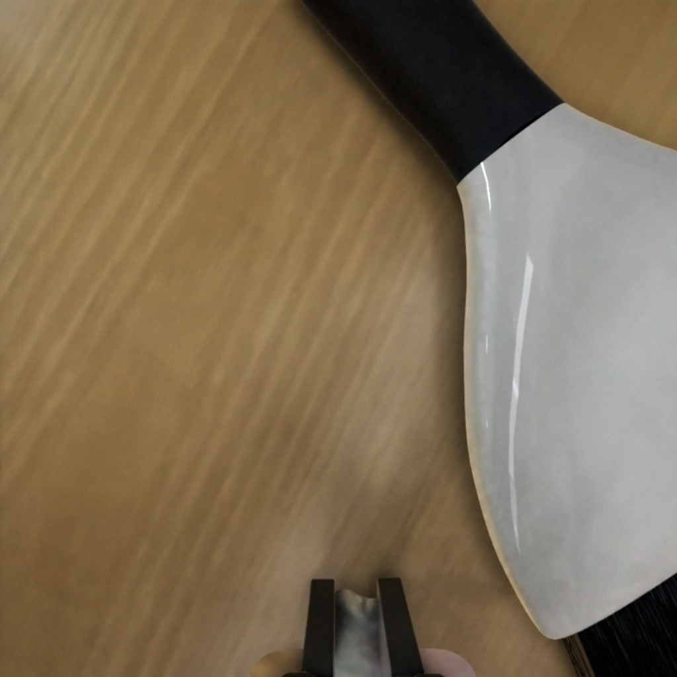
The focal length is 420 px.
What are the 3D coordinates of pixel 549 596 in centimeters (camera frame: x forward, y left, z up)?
(11.6, -5.9, -7.2)

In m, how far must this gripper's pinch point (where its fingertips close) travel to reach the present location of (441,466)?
0.05

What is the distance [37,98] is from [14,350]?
86 millimetres

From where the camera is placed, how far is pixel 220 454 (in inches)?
5.63

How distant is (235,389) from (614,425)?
0.11m

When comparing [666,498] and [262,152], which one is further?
[262,152]

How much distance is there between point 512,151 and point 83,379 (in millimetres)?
151

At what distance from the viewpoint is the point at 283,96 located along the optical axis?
0.14 m

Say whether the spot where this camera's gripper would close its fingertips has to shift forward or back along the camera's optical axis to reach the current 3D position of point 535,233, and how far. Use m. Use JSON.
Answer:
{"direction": "back", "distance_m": 0.017}

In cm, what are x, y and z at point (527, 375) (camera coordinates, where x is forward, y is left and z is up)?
(11.1, -5.0, -1.0)

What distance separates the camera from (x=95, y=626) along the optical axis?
0.466 feet

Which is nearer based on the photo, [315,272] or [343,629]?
[343,629]

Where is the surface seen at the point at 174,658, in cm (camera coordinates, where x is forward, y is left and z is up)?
(14.2, 5.6, -10.9)

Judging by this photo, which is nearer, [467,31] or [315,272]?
[467,31]

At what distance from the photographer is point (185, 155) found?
0.471ft

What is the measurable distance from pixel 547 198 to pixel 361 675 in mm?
143

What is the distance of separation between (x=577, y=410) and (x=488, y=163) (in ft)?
0.23

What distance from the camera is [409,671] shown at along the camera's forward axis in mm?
91

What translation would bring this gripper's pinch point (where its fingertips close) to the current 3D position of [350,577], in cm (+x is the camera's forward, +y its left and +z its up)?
(1.6, 0.1, 0.1)

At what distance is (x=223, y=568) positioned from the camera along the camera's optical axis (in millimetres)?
143

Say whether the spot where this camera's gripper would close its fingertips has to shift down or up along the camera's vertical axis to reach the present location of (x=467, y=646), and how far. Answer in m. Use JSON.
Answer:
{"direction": "down", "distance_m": 0.023}

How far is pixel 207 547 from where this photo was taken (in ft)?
0.47

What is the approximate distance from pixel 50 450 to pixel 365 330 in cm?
11.5

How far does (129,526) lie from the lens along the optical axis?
0.14 m

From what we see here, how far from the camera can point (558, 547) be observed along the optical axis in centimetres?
11.4
